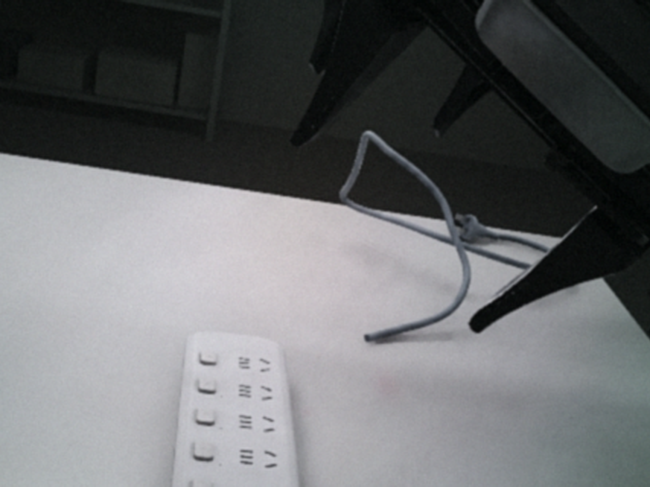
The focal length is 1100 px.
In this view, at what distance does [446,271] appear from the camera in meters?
1.095

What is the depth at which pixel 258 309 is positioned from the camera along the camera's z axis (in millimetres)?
919

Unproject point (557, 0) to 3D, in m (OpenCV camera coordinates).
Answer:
(0.070, -0.073, 0.331)

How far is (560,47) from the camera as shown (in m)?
0.333

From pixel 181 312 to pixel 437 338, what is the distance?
0.216 metres

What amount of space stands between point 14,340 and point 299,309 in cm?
25.0

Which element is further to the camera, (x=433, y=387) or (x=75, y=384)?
(x=433, y=387)

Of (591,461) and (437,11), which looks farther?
(591,461)

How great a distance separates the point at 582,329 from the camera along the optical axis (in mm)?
1005

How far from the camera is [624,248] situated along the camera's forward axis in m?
0.401

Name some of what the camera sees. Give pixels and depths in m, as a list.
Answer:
- grey power cord (465, 229): 1.198 m

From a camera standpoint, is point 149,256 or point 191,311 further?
point 149,256

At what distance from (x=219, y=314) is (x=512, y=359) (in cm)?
24.4

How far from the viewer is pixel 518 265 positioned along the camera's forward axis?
104.5 centimetres

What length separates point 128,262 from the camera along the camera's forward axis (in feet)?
3.186

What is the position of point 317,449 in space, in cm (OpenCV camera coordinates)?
(-0.5, 13.4, 71.2)

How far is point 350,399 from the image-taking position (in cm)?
78.9

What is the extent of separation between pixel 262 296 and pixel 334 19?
0.259 m
